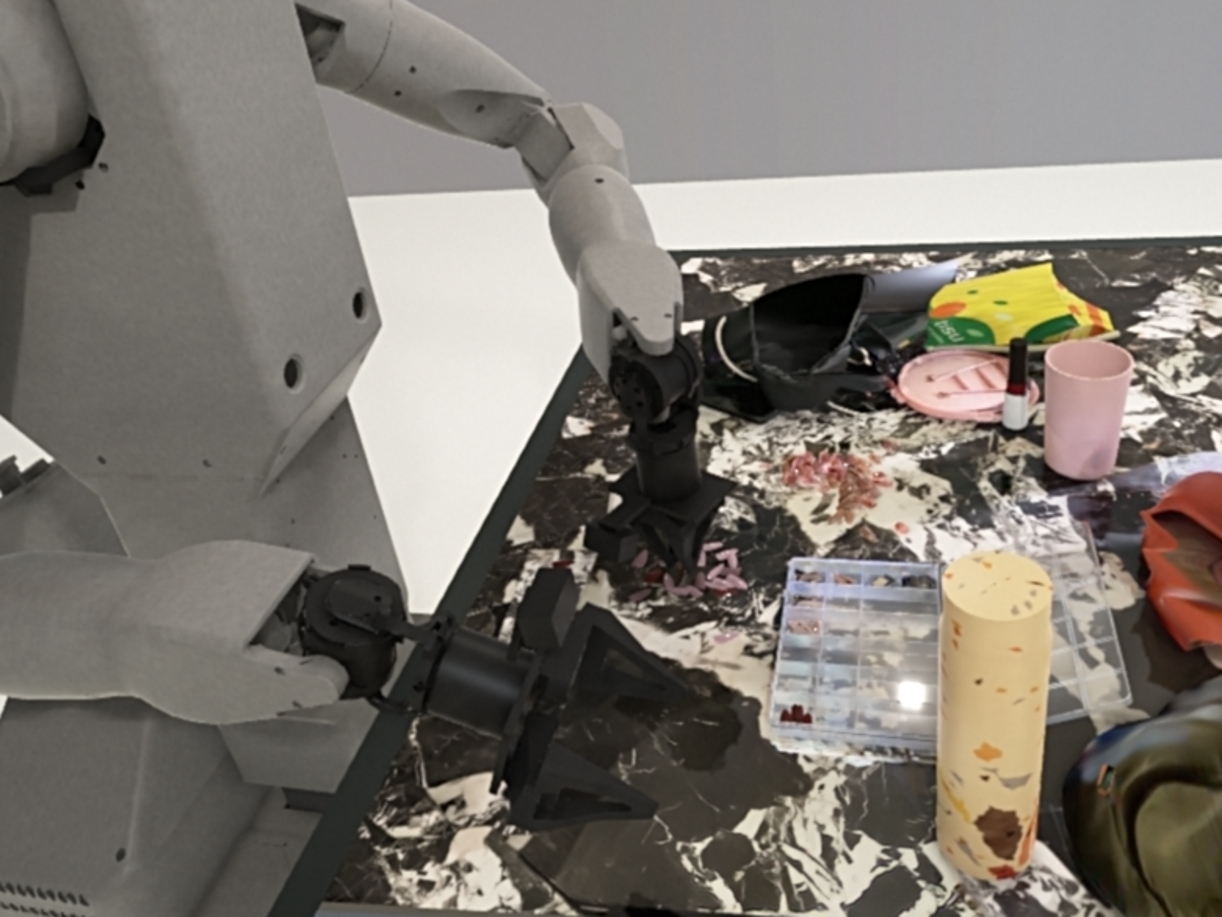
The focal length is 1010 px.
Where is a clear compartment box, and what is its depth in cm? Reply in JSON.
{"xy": [881, 660], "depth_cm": 86.7}
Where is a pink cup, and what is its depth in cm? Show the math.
Pixel: (1103, 387)
Edge pixels: (1089, 340), (1089, 477)
Span in the image = 477 − 340 = 137 px
Real span ≈ 14.1 cm
Depth = focal length × real span ÷ span in the image = 1010 × 14.1 ÷ 137 = 103.9 cm
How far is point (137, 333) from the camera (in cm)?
78.2
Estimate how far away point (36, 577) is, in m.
0.713
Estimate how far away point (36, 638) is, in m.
0.688
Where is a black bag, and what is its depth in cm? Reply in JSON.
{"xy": [760, 340], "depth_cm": 126.3}
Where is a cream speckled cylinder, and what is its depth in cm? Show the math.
Pixel: (978, 756)
Edge pixels: (938, 714), (1046, 716)
Span in the image = √((1046 − 938)² + (716 − 714)²) = 108 px
Real span ≈ 6.4 cm
Depth = focal length × real span ÷ span in the image = 1010 × 6.4 ÷ 108 = 59.9 cm
